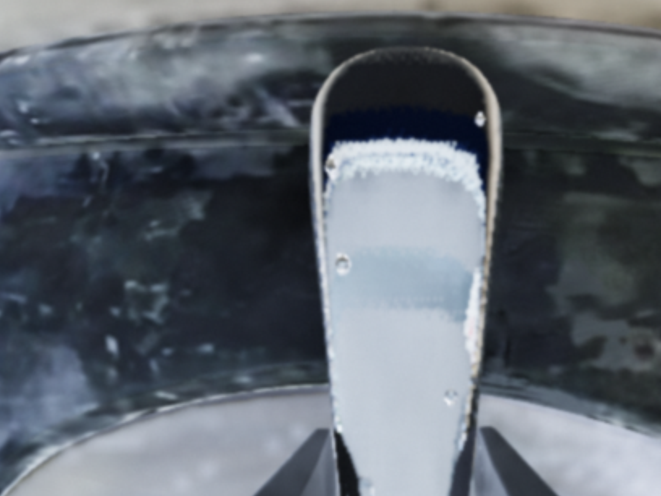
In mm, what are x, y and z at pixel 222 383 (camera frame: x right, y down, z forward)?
(-49, 59, 242)

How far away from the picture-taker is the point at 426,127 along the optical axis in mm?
127

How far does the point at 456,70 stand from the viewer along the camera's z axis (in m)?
0.132

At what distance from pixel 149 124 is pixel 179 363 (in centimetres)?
12.4

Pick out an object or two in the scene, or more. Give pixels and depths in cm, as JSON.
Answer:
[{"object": "silver tap lever", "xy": [375, 140], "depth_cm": 12.8}]

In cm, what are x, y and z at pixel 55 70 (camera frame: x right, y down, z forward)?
(-13.5, -8.4, 24.1)

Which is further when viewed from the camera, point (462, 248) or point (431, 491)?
point (462, 248)

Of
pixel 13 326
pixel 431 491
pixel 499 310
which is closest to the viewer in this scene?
pixel 431 491

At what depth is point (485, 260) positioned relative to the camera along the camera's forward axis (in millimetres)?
114

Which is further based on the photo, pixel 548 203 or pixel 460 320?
pixel 548 203

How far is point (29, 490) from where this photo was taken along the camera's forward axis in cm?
26.3

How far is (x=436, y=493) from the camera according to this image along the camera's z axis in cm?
9.2

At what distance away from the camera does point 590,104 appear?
0.228 metres

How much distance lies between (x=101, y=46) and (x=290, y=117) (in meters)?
0.098

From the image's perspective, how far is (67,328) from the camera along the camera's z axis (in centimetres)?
25.7

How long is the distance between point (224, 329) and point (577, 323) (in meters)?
0.154

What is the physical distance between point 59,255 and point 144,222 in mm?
53

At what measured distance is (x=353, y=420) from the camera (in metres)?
0.102
